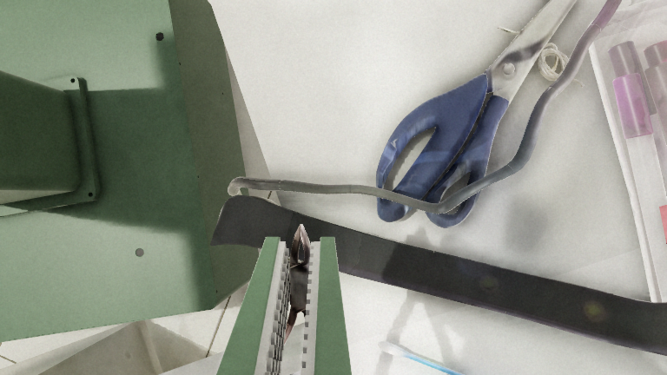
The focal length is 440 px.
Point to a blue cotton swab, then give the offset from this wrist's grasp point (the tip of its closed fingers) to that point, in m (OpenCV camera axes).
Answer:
(386, 349), offset (0.037, 0.049, 0.061)

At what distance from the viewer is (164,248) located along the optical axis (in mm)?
627

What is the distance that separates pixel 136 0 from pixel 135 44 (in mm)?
64

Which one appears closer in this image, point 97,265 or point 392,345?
point 392,345

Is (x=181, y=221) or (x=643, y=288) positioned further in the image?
(x=181, y=221)

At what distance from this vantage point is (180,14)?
2.199 ft

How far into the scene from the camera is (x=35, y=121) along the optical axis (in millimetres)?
553

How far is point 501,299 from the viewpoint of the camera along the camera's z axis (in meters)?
0.200

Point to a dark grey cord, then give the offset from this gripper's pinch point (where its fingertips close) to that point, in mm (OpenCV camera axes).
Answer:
[531,127], offset (91, -53, 29)

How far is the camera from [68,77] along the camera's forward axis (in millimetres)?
629

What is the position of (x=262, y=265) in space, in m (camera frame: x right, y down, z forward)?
(-0.021, 0.024, 0.134)

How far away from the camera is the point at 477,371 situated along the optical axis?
213 mm

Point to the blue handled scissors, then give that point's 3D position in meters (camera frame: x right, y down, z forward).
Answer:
[452,119], at (0.056, -0.032, 0.206)

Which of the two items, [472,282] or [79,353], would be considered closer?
[472,282]

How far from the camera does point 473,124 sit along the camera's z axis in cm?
20.8

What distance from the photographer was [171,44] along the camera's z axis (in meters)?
0.630

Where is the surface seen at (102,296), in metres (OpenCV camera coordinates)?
(-0.331, 0.156, 0.633)

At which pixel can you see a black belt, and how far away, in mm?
(561, 297), 196 mm

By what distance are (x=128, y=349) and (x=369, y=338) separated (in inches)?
32.45

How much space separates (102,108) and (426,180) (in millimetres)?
582

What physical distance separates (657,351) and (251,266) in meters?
0.701
